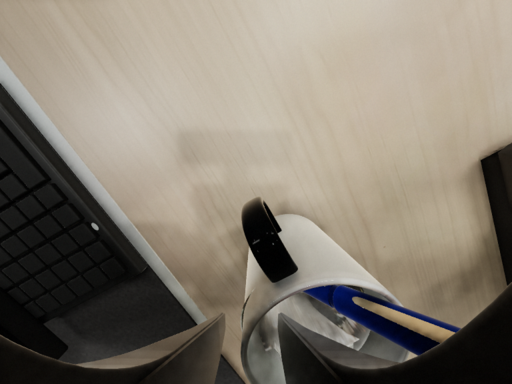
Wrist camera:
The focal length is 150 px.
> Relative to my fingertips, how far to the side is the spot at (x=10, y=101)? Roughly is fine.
19cm left.
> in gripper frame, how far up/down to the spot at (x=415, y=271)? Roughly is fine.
3cm down.
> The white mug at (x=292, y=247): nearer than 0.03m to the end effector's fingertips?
No.
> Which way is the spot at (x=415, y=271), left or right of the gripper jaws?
Right.
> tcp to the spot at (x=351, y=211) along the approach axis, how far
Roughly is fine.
7cm.
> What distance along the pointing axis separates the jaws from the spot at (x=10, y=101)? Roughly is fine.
5cm.
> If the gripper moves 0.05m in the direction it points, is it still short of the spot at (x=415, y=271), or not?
Yes.
